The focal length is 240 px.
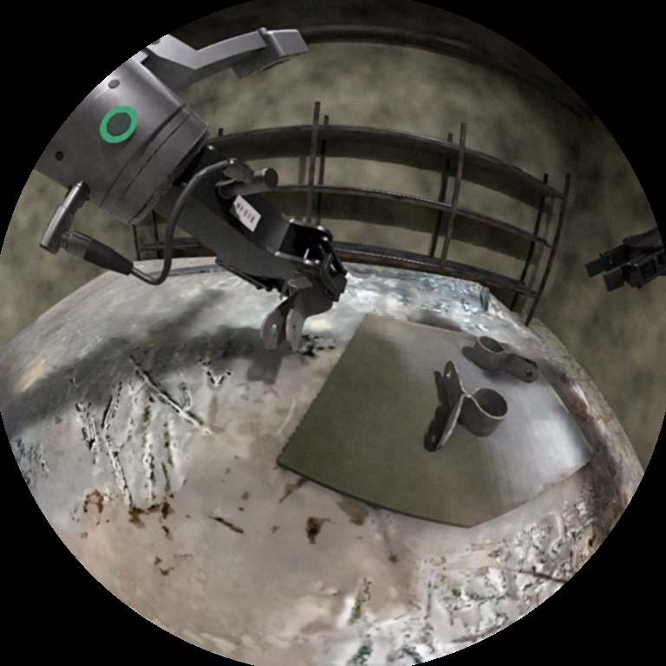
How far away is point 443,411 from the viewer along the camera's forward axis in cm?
18.1

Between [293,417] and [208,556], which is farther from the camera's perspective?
[293,417]

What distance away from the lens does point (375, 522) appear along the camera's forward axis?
0.364 feet

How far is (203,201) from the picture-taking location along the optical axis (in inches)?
2.98

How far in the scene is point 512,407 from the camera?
18.2cm

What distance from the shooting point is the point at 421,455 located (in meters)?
0.14

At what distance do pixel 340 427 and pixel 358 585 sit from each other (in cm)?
11.4

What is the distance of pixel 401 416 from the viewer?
17.6cm

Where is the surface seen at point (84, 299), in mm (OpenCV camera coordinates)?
(-578, -78, 324)

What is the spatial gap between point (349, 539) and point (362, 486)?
0.04 m

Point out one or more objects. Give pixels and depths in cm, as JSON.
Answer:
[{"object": "grey steel ring clamp", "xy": [288, 324], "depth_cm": 13.8}]

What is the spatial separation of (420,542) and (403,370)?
0.516 ft

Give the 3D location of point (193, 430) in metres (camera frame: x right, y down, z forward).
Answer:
(-0.110, 0.077, 0.153)

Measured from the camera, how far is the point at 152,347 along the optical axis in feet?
0.75

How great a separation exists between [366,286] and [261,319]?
0.21m

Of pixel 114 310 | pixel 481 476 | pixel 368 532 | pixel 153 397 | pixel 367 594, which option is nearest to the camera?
pixel 367 594

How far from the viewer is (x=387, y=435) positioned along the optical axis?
0.16 metres

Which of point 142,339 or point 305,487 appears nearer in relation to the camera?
point 305,487
